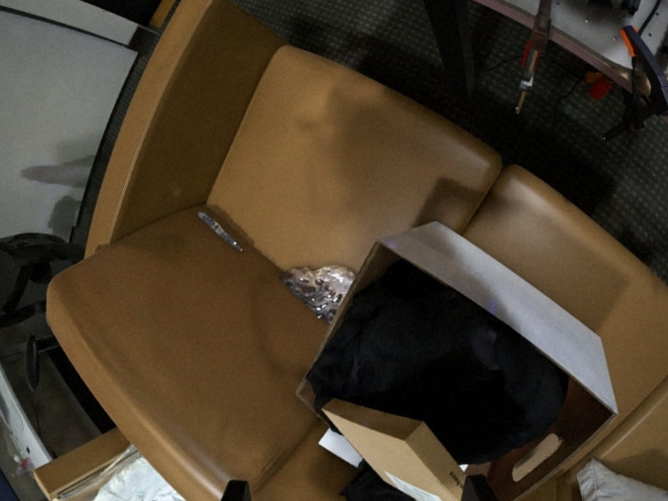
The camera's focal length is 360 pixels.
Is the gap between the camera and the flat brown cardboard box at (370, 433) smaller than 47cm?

yes

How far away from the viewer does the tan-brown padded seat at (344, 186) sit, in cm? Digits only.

73.1

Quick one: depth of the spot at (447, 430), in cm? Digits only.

38.7

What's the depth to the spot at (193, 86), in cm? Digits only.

65.7

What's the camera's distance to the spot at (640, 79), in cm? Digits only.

28.7

